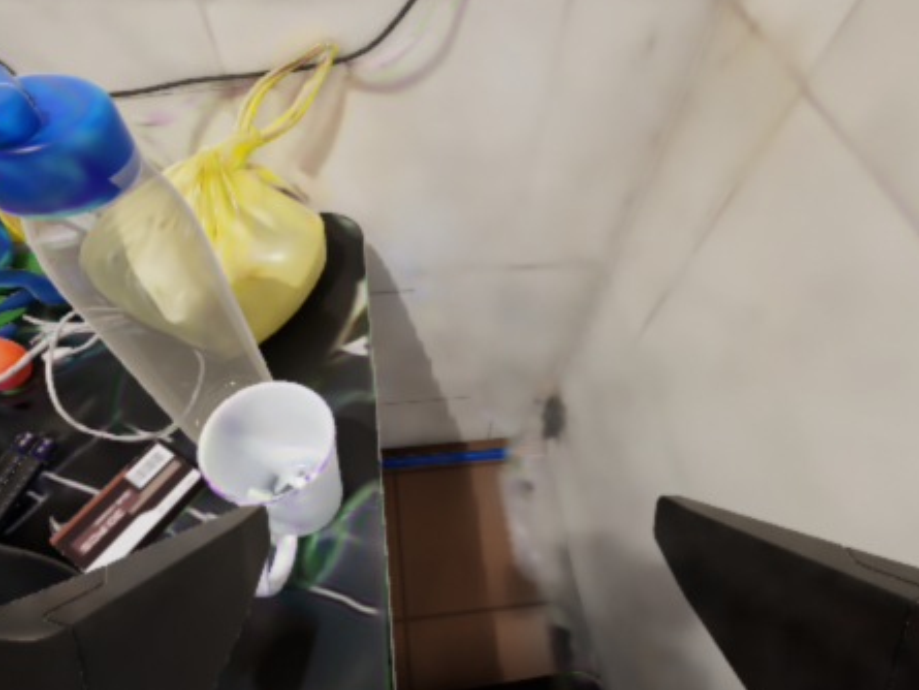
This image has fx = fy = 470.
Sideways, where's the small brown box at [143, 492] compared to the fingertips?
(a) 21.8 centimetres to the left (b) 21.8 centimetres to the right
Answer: a
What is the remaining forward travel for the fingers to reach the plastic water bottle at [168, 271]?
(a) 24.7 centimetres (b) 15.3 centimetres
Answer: b
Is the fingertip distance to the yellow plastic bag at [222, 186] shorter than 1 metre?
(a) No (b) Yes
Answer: b
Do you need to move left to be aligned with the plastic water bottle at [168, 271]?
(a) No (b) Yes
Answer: b
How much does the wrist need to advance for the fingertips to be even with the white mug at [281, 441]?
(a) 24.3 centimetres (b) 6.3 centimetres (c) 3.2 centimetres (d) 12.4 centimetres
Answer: a
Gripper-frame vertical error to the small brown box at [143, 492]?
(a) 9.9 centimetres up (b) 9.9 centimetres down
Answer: b
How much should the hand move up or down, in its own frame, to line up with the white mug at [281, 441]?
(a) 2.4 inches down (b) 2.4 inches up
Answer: a
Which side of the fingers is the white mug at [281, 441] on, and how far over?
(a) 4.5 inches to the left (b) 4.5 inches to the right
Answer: a
